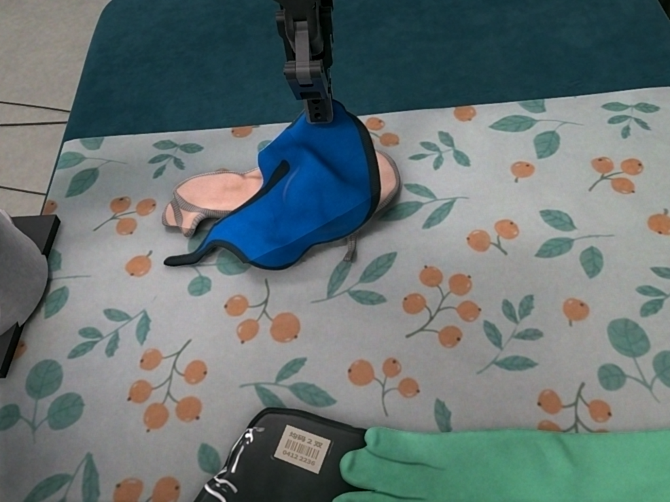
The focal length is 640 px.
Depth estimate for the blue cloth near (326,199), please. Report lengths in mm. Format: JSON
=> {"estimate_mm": 535}
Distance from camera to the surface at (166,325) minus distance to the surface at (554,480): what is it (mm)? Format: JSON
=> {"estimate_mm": 112}
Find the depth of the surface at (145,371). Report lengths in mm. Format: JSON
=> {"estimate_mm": 522}
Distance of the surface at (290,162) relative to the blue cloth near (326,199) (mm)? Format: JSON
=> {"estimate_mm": 58}
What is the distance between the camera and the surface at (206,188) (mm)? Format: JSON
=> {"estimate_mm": 630}
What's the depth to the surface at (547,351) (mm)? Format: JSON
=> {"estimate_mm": 499}
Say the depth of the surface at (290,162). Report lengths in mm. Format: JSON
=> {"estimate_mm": 568}
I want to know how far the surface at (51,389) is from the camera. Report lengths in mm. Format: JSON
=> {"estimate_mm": 520}
